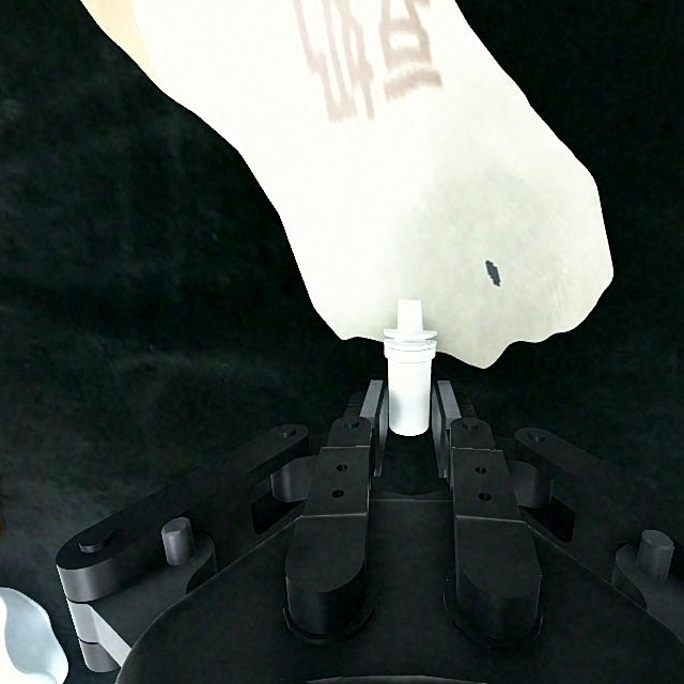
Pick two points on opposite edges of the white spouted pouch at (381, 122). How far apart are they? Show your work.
True size ~ 8.4 cm
Opposite edges: (273, 205), (483, 45)
Apparent size = sqrt((483 - 273)**2 + (205 - 45)**2) = 264 px
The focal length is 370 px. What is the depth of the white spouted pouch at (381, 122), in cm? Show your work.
Distance = focal length * true size / apparent size = 370 * 8.4 / 264 = 11.8 cm
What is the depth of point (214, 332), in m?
0.197
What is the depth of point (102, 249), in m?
0.189
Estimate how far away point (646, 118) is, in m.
0.161
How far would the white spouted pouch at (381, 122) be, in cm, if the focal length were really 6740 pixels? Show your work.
Distance = focal length * true size / apparent size = 6740 * 8.4 / 264 = 214.5 cm
